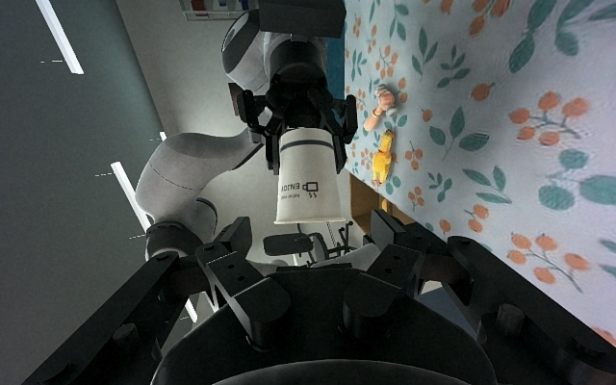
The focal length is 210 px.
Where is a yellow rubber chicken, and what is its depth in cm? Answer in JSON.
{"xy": [384, 162], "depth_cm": 51.6}
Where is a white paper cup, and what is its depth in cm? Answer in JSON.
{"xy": [305, 166], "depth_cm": 18.0}
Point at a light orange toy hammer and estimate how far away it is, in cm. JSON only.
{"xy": [387, 102], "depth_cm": 46.2}
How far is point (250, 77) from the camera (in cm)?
34.7
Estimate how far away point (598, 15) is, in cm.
19.3
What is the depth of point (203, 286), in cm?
9.8
